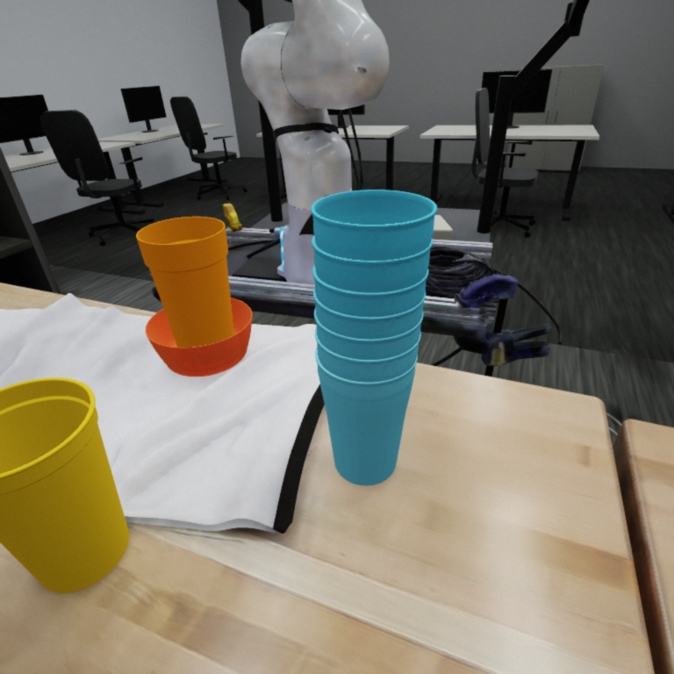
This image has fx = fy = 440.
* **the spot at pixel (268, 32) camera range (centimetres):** 61.9
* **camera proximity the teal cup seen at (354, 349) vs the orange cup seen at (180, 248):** teal cup
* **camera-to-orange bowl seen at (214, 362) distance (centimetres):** 48.0
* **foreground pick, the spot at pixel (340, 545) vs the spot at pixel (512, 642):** spot at pixel (512, 642)
